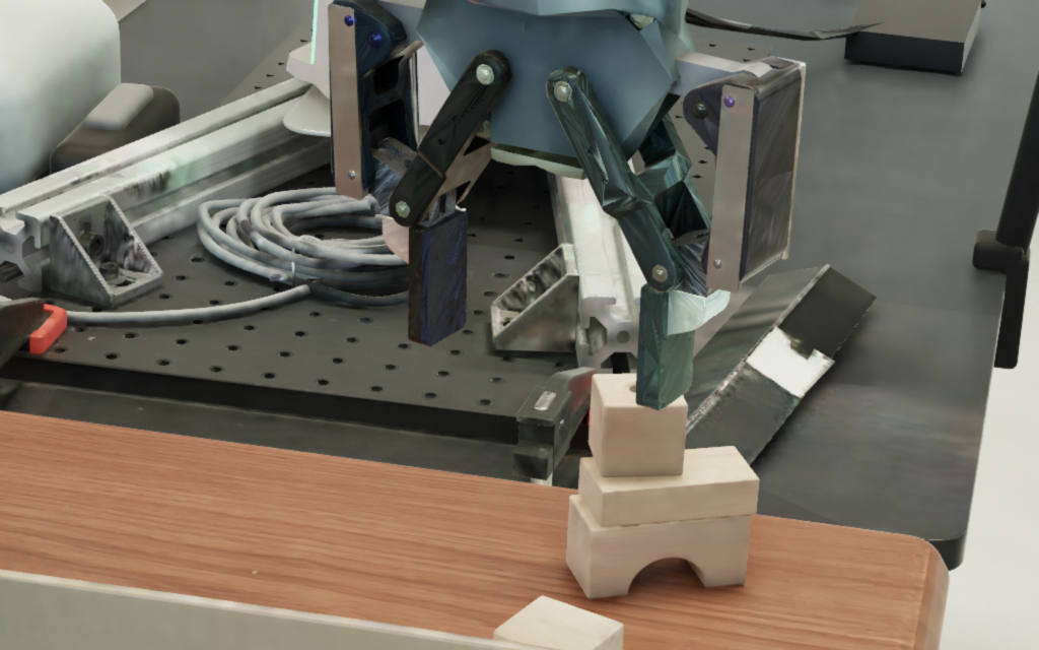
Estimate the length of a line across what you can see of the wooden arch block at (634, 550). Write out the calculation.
Physical span ≈ 6.6 cm
Endpoints: (567, 545), (746, 560)
Span in pixels = √((746 - 567)² + (560 - 545)²) = 180 px
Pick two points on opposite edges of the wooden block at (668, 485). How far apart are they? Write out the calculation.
Physical span ≈ 6.6 cm
Endpoints: (578, 493), (758, 479)
Span in pixels = √((758 - 578)² + (493 - 479)²) = 181 px
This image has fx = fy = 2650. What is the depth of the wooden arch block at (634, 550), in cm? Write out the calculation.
Distance = focal length · physical span / span in pixels = 2650 · 6.6 / 180 = 97.2 cm
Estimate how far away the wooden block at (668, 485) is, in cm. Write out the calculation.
Distance = focal length · physical span / span in pixels = 2650 · 6.6 / 181 = 96.6 cm
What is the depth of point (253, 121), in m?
1.429
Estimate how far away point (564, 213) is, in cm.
133.7
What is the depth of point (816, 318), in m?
1.303
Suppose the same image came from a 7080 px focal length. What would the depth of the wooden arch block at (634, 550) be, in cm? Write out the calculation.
Distance = focal length · physical span / span in pixels = 7080 · 6.6 / 180 = 259.6 cm
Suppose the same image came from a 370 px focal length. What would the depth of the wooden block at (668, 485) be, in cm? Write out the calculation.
Distance = focal length · physical span / span in pixels = 370 · 6.6 / 181 = 13.5 cm
